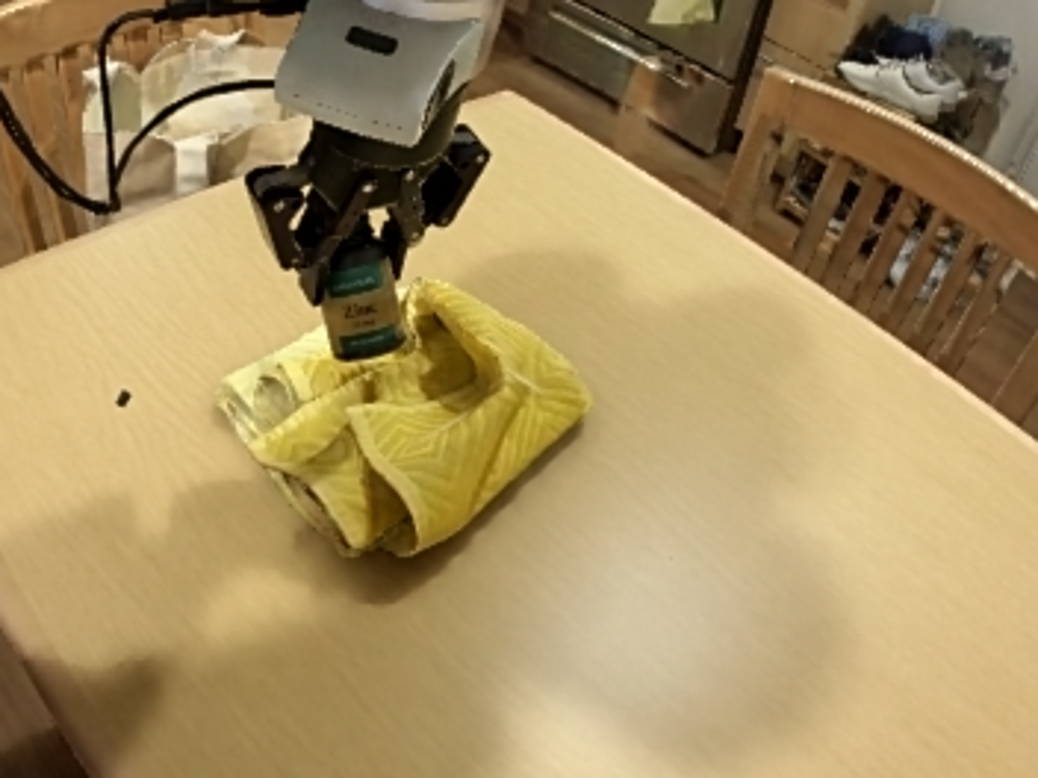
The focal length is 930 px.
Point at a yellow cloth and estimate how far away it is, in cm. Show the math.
Pixel: (452, 411)
Edges: (289, 501), (497, 312)
Span in the image = √((497 − 289)² + (501 − 312)²) = 281 px
True span ≈ 19.8 cm
Distance = focal length × true span / span in the image = 930 × 19.8 / 281 = 65.5 cm
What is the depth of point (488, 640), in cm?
54.3
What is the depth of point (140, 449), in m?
0.612
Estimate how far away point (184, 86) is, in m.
1.037
